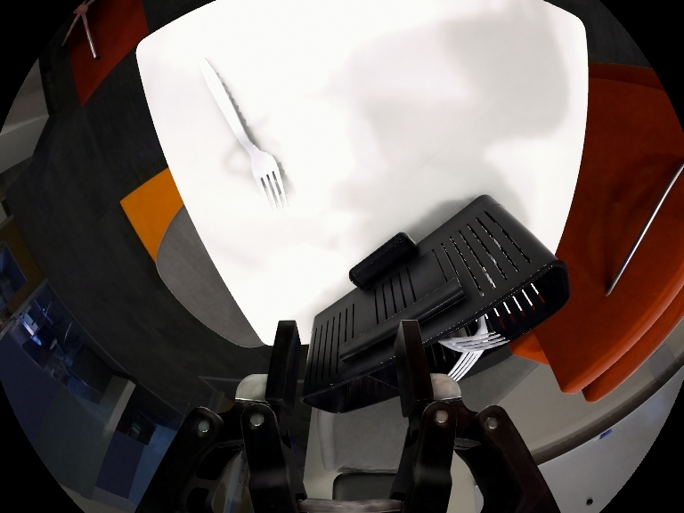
How far past the fingertips, in the pointing direction, is the white fork near 447,342? Use cm.
Looks like 1.8 centimeters.
Nearer to the end effector: pixel 219,122 or pixel 316,115?
That would be pixel 316,115.
Approach-axis distance from fingertips to pixel 412,97, please. Use cm.
About 14.5 centimeters along the axis.
Please report the left/right offset of the white fork near 447,342 from the gripper. Use cm.
Maybe 6.9 centimeters right.
How far must the arm move sideways so the gripper is aligned with pixel 412,97? Use cm.
Close to 5.4 centimeters right.
